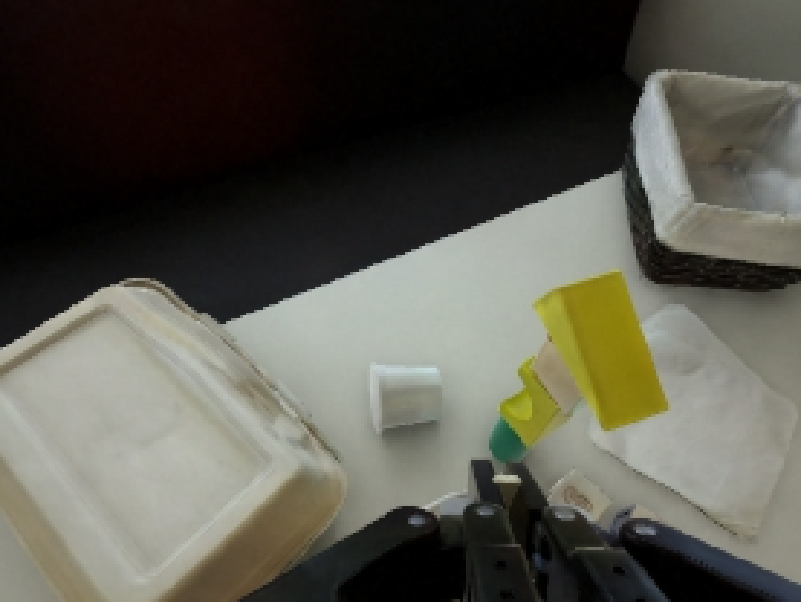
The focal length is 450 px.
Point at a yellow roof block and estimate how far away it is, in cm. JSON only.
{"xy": [600, 357], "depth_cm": 17.6}
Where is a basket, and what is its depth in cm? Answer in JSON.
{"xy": [695, 154], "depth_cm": 45.4}
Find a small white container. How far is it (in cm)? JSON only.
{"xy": [414, 400], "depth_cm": 30.4}
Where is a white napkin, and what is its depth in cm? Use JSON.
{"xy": [683, 319], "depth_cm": 38.2}
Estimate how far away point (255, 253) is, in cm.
73.3
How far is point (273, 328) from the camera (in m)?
0.373
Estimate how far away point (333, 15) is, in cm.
69.7
